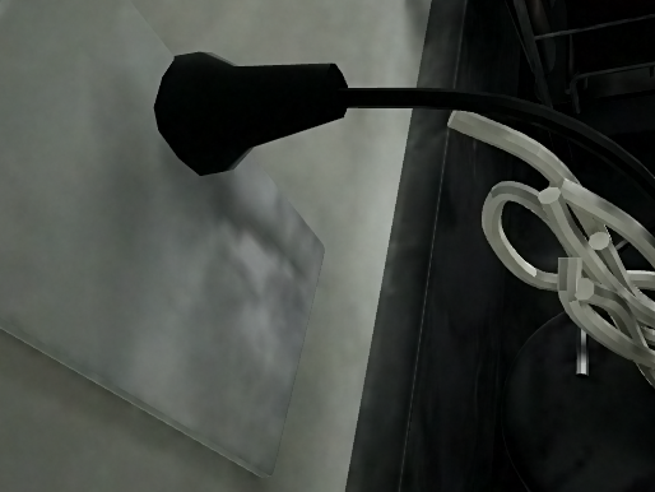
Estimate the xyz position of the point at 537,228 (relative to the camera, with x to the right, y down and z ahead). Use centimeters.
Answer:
(11.3, -0.9, 36.1)

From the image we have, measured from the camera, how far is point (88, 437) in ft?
0.42

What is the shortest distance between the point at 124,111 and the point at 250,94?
0.081 feet

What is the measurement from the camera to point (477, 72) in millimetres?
333

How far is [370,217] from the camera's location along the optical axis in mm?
250

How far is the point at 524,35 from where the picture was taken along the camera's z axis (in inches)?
11.65

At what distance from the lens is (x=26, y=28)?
11.5 cm

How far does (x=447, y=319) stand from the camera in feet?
0.86

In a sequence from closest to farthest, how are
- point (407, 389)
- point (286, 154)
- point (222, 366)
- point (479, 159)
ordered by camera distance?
point (222, 366) → point (286, 154) → point (407, 389) → point (479, 159)

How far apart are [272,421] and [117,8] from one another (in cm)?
10.2

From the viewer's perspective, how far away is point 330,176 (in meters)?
0.22

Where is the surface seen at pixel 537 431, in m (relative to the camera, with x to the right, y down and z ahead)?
(0.073, 0.065, 0.235)

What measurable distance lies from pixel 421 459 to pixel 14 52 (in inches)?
6.80

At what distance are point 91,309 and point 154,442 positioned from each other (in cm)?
3.6

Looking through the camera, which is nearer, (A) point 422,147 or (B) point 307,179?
(B) point 307,179

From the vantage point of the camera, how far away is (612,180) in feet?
1.17

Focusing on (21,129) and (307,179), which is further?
(307,179)

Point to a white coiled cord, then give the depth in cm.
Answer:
(584,282), 15.0 cm
